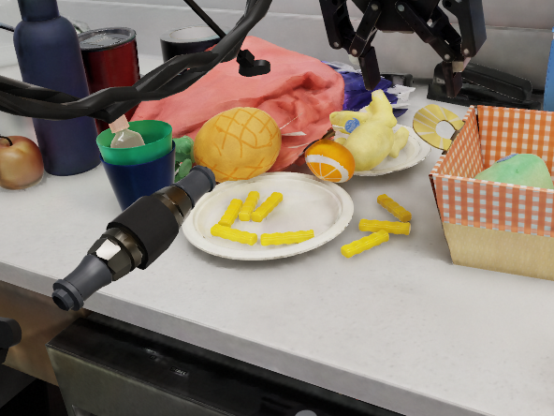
**Question:** Please report the distance between the lens and the surface at (472, 257). (in inches) A rough figure will do.
**Answer:** 25 inches

**Question:** Who's closer to the camera, the orange fruit plushie at (319, 154) or the surface at (141, 65)?
**Answer:** the orange fruit plushie at (319, 154)

**Question:** Using depth, how far is the surface at (53, 29) from the surface at (386, 179) in inches? A rough figure will do.
**Answer:** 17 inches

**Question:** From the camera, how far is the surface at (225, 124) in inches? A rough figure will do.
**Answer:** 30 inches

**Question:** Could you work out the distance between the orange fruit plushie at (319, 154) and the surface at (472, 257) in inches? A rough figure will do.
**Answer:** 8 inches

**Question:** is the camera less than 10 inches away from the surface at (195, 231)
**Answer:** no

